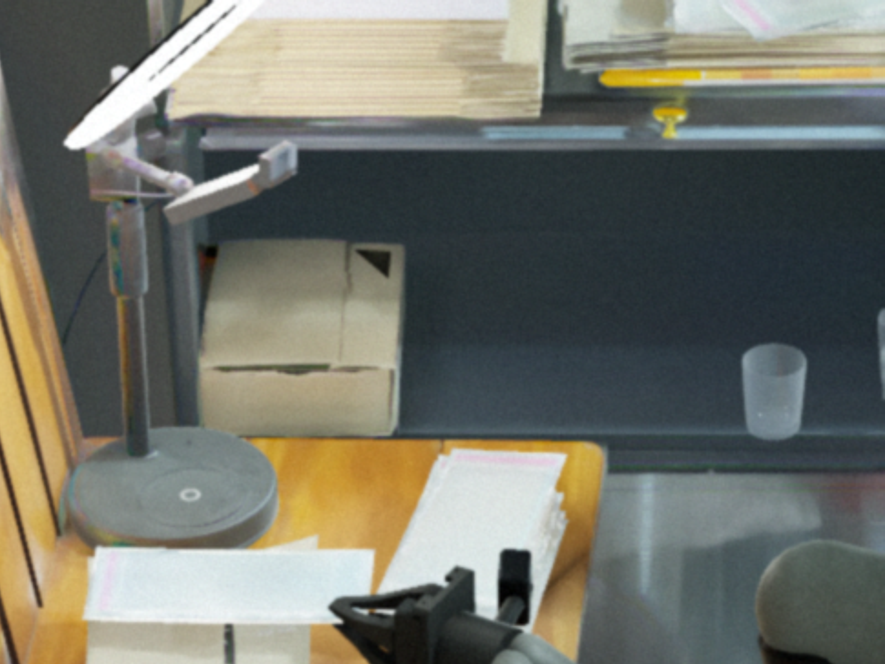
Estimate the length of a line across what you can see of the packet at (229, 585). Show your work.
True span ≈ 20.5 cm
Edges: (89, 584), (370, 587)
Span in pixels = √((370 − 89)² + (587 − 584)²) = 281 px
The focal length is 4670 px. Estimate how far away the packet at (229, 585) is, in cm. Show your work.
Distance from the camera = focal length × true span / span in pixels = 4670 × 20.5 / 281 = 340.7 cm
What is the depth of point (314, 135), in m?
3.629
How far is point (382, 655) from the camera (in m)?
3.338
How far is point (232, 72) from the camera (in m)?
3.580
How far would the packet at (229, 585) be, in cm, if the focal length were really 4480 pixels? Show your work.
Distance from the camera = focal length × true span / span in pixels = 4480 × 20.5 / 281 = 326.8 cm
